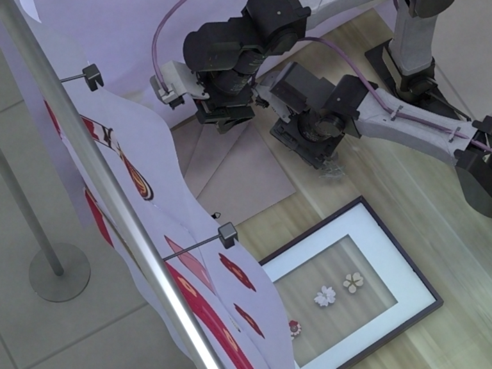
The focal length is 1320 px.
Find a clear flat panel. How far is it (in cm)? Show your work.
Location: (344, 311)
Edge pixels: (293, 320), (372, 267)
Size in pixels = sqrt((372 - 293)**2 + (320 - 267)**2) = 95 px
Actual size ~ 15.9 cm
Depth = focal length * actual size / size in pixels = 1320 * 15.9 / 95 = 220.9 cm
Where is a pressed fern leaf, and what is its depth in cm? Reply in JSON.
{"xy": [339, 177], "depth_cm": 218.9}
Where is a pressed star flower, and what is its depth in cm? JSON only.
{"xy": [351, 281], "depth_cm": 216.2}
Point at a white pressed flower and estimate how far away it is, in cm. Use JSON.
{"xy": [327, 294], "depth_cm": 215.5}
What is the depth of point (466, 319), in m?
2.150
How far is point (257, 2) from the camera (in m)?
1.843
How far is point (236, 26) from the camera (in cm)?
185.5
